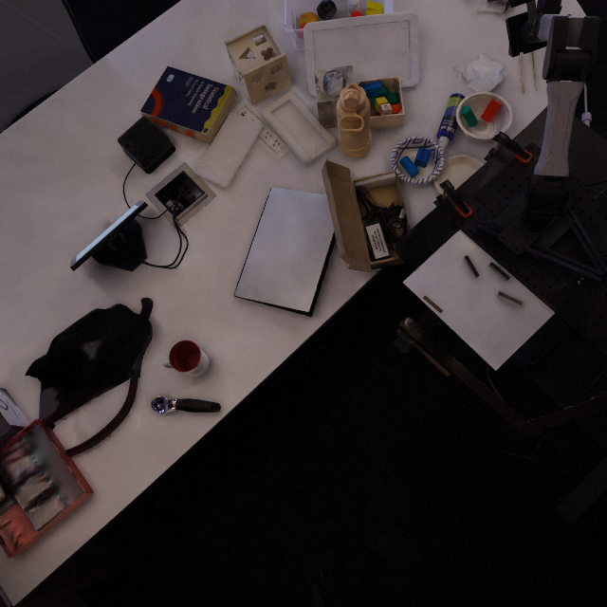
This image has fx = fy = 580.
**Question:** Tell me the distance between the camera and pixel <229, 84>. [meters] Leave out the unit.
**Answer:** 1.83

**Question:** Tell me the distance between the camera and the black shoulder bag at pixel <117, 352>. [meters] Leave out the unit.
**Answer:** 1.59

**Question:** Tell me the distance between the camera and the black small box at pixel <144, 134>. [meters] Leave out the unit.
**Answer:** 1.73

**Question:** Tell me the distance between the camera and the white rectangular sheet at pixel <490, 295>. [meters] Leave out the unit.
**Answer:** 1.39

**Question:** Tell me the distance between the camera and the silver laptop at pixel <292, 241>. [meters] Leave out the unit.
**Answer:** 1.61

